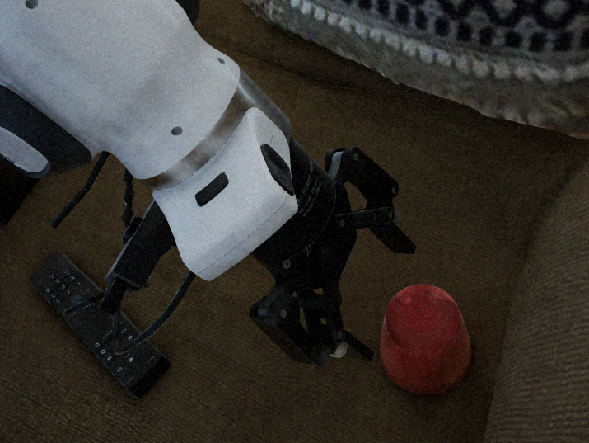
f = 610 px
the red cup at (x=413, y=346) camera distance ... 451 mm
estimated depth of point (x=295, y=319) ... 391 mm
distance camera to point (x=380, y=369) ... 532 mm
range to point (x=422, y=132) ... 652 mm
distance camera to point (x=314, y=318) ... 434 mm
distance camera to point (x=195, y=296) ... 599 mm
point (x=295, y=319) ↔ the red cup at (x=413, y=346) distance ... 111 mm
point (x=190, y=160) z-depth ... 321 mm
